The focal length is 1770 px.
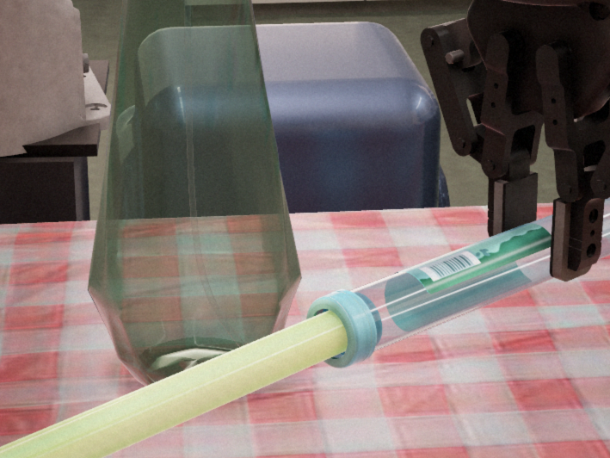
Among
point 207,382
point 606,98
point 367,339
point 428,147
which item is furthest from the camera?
point 428,147

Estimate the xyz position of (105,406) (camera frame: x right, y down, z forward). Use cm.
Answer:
(-7.1, 6.3, 62.9)

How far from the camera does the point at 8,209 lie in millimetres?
1166

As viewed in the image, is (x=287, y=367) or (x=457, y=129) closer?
(x=287, y=367)

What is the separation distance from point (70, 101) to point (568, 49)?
52.9 centimetres

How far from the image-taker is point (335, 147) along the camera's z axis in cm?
120.9

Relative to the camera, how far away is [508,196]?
781mm

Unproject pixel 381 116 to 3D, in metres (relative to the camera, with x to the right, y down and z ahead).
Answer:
(0.052, -0.077, 1.207)

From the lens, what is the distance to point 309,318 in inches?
27.94

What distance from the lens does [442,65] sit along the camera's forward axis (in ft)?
2.577

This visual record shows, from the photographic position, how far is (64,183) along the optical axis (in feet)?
3.814

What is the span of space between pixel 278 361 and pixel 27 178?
1.713 ft

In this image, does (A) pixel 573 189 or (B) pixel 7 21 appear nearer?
(A) pixel 573 189

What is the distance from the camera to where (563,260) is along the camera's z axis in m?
0.765

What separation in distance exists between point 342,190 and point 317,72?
3.40 inches

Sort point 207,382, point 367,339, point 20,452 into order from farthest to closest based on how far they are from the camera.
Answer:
point 367,339
point 207,382
point 20,452

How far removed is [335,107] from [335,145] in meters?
0.026

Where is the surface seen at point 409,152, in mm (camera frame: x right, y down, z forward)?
(72, -52, 1217)

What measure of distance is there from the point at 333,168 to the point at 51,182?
0.194m

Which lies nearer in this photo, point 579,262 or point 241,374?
point 241,374

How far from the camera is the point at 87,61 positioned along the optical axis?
48.25 inches

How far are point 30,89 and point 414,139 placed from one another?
0.862ft

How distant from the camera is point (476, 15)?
2.509 ft
